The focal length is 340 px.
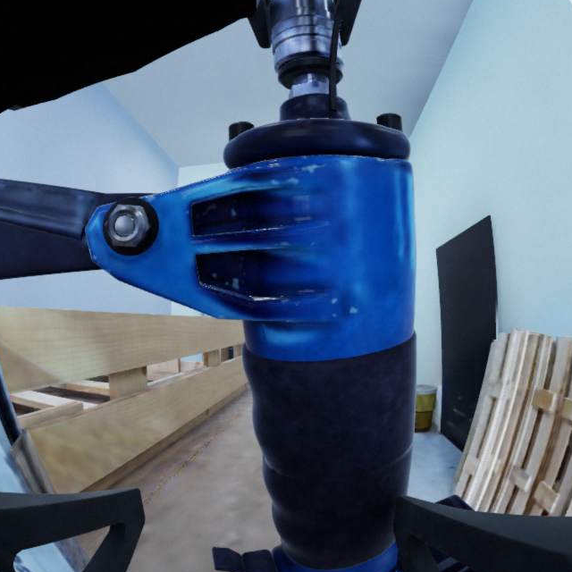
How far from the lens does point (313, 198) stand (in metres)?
0.073

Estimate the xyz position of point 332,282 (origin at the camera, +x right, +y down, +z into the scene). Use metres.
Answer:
(0.010, -0.001, 0.076)

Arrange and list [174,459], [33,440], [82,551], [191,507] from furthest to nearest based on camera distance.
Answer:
[174,459] → [191,507] → [33,440] → [82,551]

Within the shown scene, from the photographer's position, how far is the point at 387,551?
0.327ft

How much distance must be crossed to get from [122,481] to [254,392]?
41.1cm

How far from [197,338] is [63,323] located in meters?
0.366

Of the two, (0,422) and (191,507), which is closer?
(0,422)

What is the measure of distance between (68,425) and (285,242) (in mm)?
346

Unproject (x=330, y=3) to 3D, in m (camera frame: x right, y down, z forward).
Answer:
(0.013, -0.091, 0.081)

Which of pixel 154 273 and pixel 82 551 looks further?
pixel 82 551

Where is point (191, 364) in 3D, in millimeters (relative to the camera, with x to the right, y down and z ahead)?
(-318, 260, 1083)

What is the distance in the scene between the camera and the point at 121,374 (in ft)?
1.357

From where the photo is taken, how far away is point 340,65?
88 millimetres

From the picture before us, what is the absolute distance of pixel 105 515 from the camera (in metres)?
0.069

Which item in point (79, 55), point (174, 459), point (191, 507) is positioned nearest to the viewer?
point (79, 55)

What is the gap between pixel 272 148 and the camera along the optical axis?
74mm

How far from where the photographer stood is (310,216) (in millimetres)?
74

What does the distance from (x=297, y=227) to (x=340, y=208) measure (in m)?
0.011

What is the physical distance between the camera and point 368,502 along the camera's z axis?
87 mm

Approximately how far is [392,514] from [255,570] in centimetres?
5.9

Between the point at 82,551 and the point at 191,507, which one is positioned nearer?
the point at 82,551

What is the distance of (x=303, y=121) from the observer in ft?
0.235

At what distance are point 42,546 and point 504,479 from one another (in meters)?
1.799
